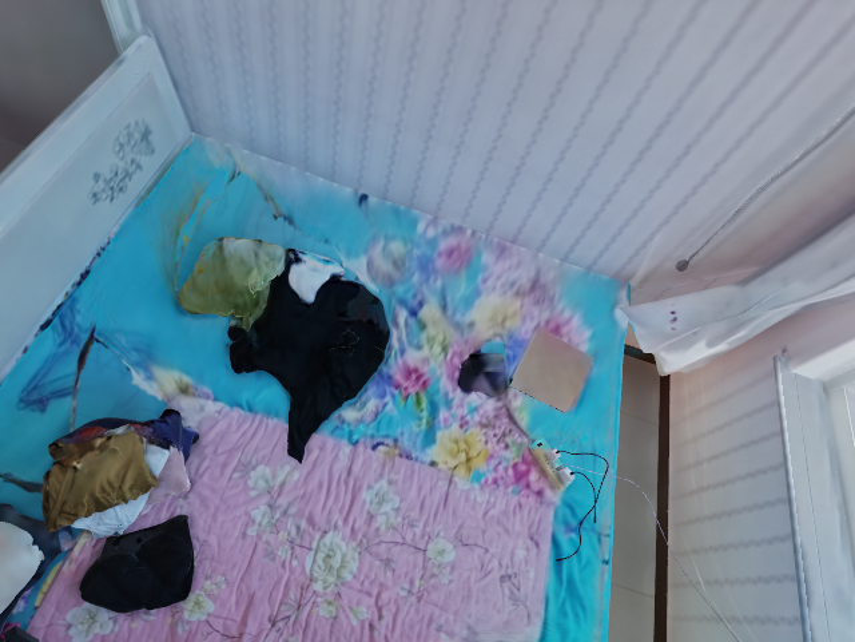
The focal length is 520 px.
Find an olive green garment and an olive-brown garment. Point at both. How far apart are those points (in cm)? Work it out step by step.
Olive green garment: at (246, 278), depth ≈ 185.3 cm
Olive-brown garment: at (120, 460), depth ≈ 137.5 cm
Offset in the image plane ≈ 54.8 cm
Depth offset = 185.3 - 137.5 = 47.8 cm
Straight-line distance = √(offset in the image plane² + depth offset²) = √(54.8² + 47.8²) = 72.7 cm
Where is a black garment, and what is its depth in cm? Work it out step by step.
Pixel: (118, 586)
Opposite edges: (127, 533), (150, 609)
Apparent size = √((150 - 127)² + (609 - 533)²) = 79 px
Actual size ≈ 22.5 cm
Depth = focal length · actual size / apparent size = 520 · 22.5 / 79 = 148.1 cm
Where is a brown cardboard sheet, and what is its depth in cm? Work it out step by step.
Pixel: (559, 384)
Opposite edges: (524, 357), (580, 385)
Apparent size = √((580 - 524)² + (385 - 357)²) = 63 px
Actual size ≈ 24.0 cm
Depth = focal length · actual size / apparent size = 520 · 24.0 / 63 = 198.1 cm
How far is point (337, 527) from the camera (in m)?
1.605
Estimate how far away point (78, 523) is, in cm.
140.0
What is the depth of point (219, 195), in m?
2.101
